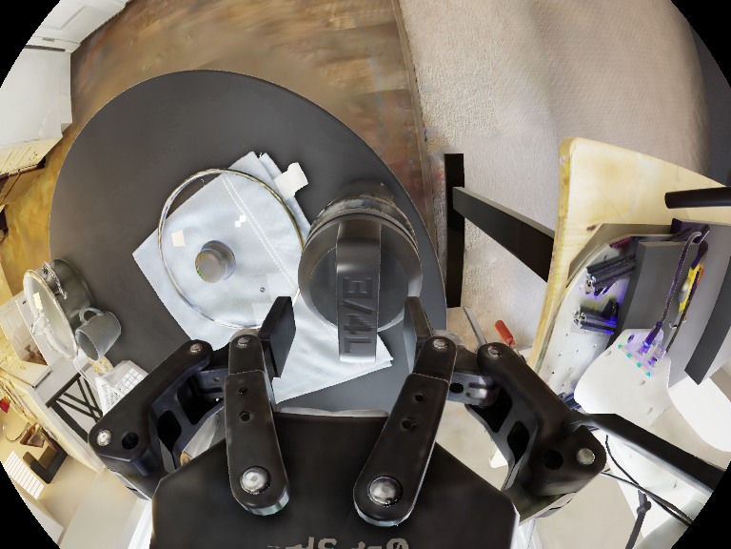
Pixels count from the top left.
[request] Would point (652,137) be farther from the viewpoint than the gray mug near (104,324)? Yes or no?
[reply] Yes
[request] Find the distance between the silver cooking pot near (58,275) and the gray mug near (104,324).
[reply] 17.5 centimeters
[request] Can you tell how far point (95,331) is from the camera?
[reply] 40.8 centimeters
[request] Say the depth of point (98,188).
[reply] 36.0 centimeters
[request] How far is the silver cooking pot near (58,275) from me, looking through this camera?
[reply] 37.4 centimeters
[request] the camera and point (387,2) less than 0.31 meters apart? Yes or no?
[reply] No
